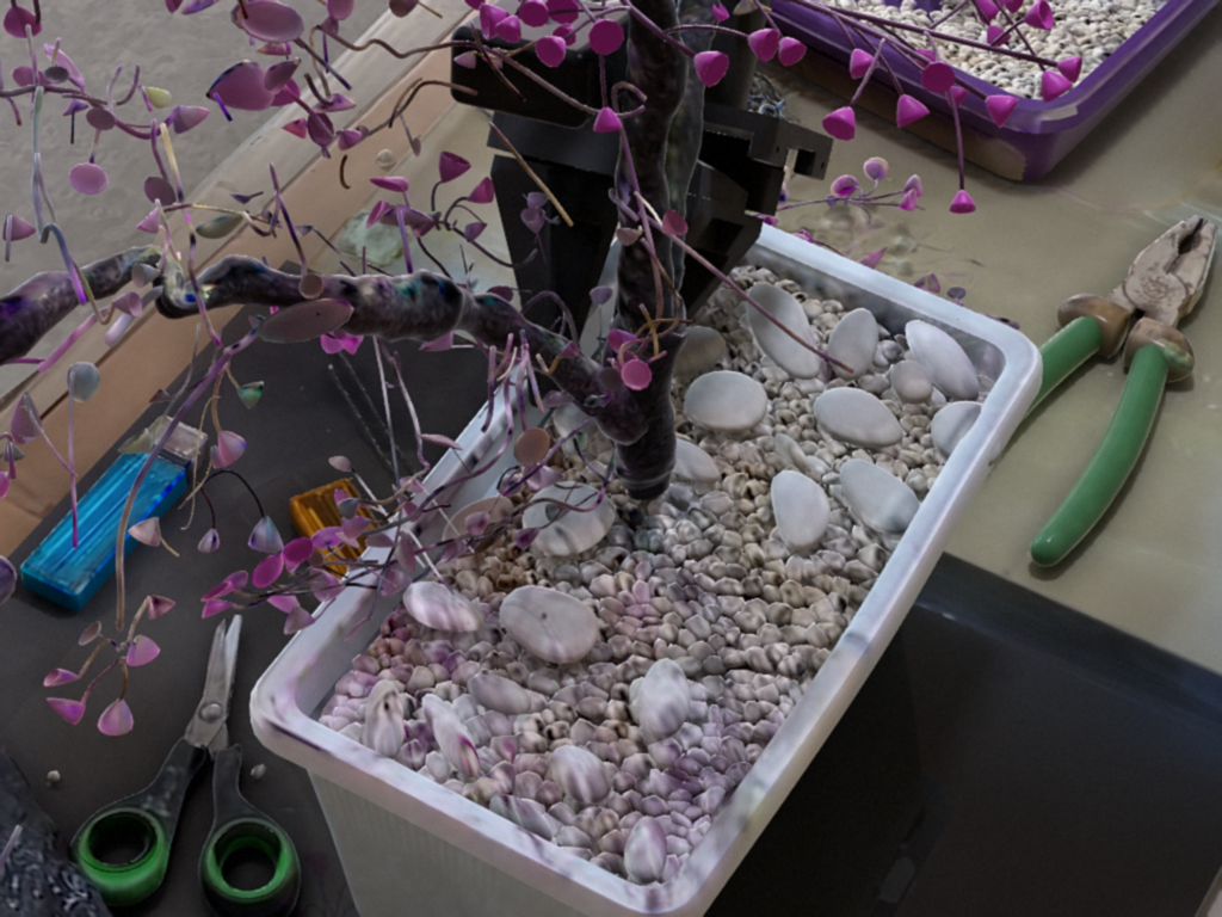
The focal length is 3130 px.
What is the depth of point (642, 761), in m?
0.890
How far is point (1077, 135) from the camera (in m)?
1.235
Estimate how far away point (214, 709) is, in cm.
103.2
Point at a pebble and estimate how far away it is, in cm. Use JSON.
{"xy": [559, 629], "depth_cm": 90.9}
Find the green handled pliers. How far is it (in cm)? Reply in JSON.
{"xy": [1161, 359], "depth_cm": 114.5}
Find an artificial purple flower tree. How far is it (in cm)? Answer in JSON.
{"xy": [668, 125], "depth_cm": 87.2}
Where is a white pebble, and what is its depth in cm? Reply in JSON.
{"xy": [857, 419], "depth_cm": 97.4}
